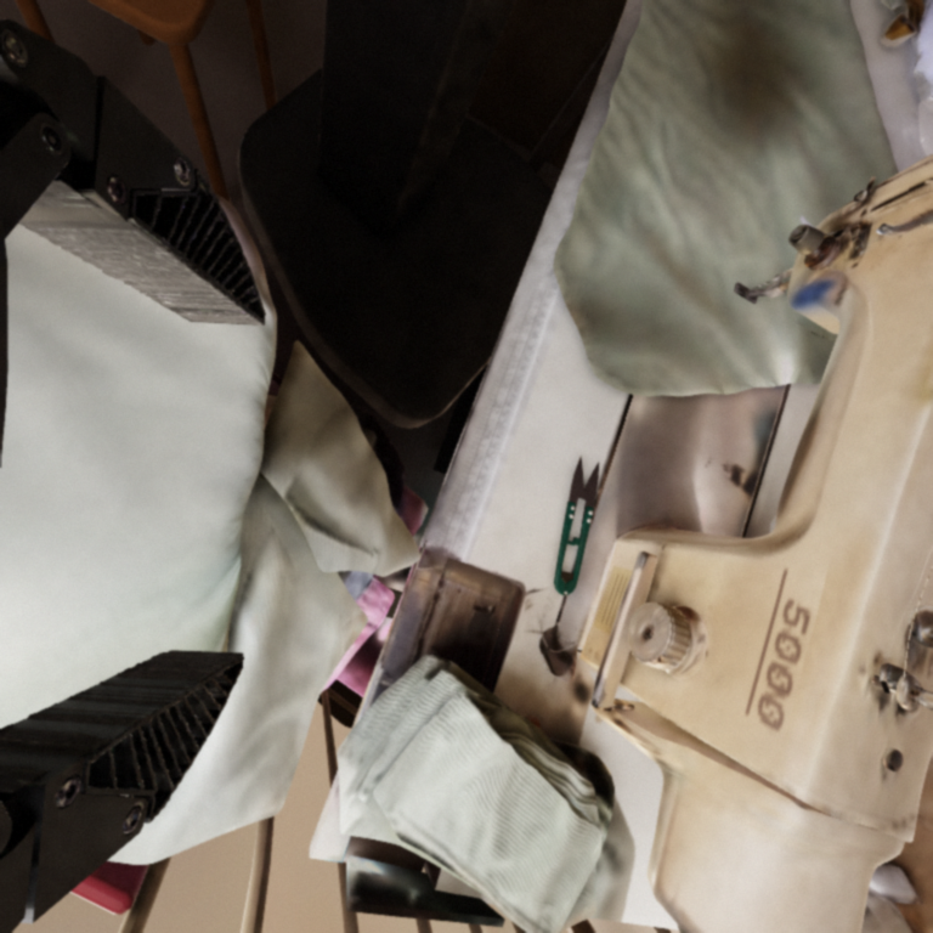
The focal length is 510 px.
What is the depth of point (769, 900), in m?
0.28
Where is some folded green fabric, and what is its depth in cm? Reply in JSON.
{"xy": [447, 785], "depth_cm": 35.6}
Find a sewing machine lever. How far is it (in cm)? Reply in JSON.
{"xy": [616, 640], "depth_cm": 39.5}
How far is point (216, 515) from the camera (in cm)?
25.7
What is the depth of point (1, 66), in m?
0.08
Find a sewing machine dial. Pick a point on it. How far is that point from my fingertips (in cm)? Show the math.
Where the fingertips would meet: at (252, 485), depth ≈ 18.8 cm
Sewing machine dial: at (650, 634), depth ≈ 36.7 cm
Ahead = object depth - fingertip depth = 36.7 - 18.8 = 17.9 cm
Right of the fingertips ≈ 21.3 cm
Down from the fingertips ≈ 11.5 cm
Distance = √(ahead² + right² + down²) = √(17.9² + 21.3² + 11.5²) = 30.1 cm
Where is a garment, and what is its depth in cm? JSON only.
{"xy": [301, 465], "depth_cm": 28.7}
